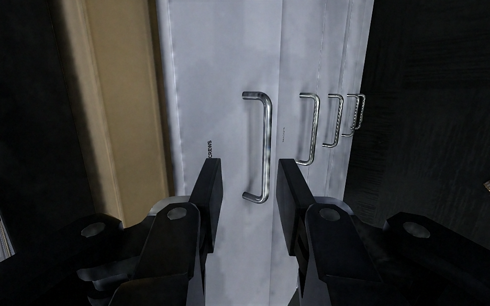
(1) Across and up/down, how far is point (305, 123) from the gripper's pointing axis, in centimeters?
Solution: right: 9.4 cm, down: 3.2 cm
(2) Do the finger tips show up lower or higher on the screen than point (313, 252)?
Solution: higher
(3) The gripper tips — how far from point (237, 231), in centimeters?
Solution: about 13.5 cm
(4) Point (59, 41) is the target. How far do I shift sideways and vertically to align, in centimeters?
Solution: left: 11.1 cm, up: 6.4 cm
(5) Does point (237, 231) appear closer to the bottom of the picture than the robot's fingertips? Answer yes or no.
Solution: yes
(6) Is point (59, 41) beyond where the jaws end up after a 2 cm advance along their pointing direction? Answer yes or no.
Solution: yes
